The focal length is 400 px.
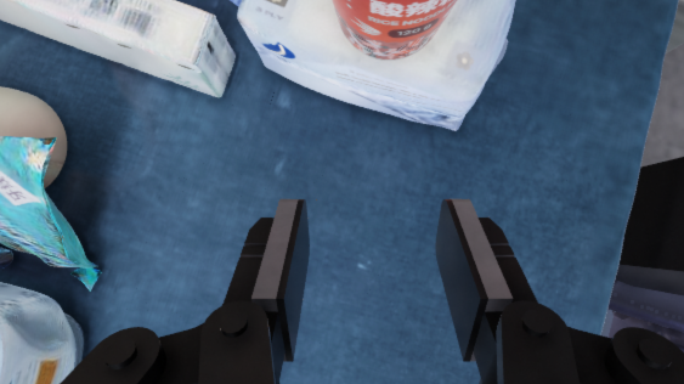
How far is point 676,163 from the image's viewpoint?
47.6 cm

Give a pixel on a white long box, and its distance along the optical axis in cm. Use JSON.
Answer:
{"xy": [201, 51], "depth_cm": 33.0}

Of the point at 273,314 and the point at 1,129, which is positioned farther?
the point at 1,129

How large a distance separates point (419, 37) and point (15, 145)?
0.920ft

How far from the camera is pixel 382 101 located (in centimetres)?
35.4

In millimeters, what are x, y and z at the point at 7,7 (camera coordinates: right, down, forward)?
(-295, -163, 365)

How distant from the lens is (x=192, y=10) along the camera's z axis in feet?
1.09

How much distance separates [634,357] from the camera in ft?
0.22

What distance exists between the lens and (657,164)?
508 millimetres

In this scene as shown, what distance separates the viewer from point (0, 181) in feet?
0.93

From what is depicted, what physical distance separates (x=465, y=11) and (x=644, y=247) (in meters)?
0.38

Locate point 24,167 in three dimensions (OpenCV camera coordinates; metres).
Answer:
(-0.215, -0.017, 0.280)

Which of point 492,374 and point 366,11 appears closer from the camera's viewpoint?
point 492,374

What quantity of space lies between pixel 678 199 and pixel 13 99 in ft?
2.29

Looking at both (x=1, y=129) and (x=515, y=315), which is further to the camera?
(x=1, y=129)

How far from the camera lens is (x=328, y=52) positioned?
0.31 m

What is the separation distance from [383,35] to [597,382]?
231mm

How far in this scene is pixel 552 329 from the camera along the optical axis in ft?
0.24
